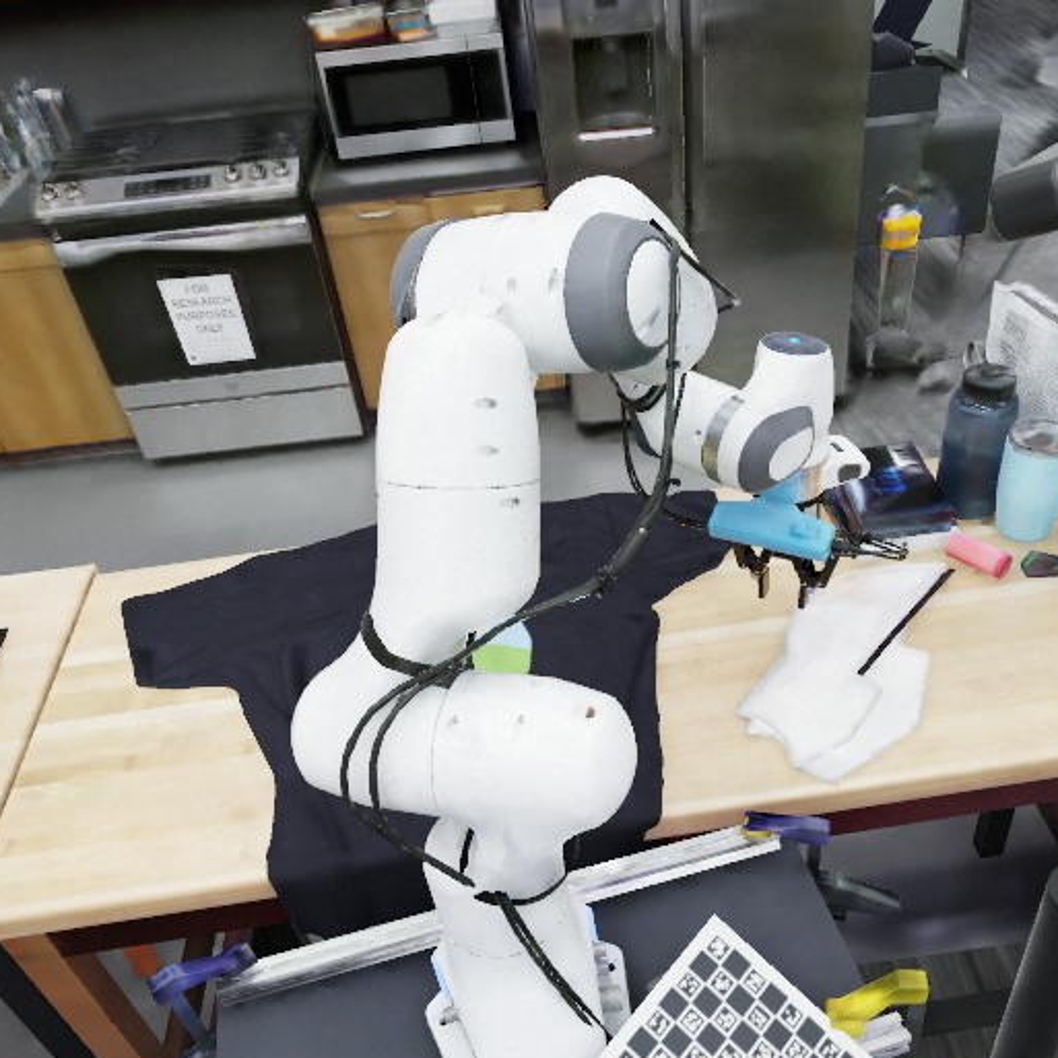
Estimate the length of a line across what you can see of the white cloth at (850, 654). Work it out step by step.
True span ≈ 20.1 cm
Edges: (789, 619), (923, 697)
Apparent span = √((923 - 789)² + (697 - 619)²) = 155 px
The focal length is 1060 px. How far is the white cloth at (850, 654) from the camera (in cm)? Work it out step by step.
Depth = focal length · true span / apparent span = 1060 · 20.1 / 155 = 137.5 cm
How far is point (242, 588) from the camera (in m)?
1.51
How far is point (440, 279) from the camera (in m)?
0.72
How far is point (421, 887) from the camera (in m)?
1.17
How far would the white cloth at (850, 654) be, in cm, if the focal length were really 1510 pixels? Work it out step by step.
Depth = focal length · true span / apparent span = 1510 · 20.1 / 155 = 195.8 cm
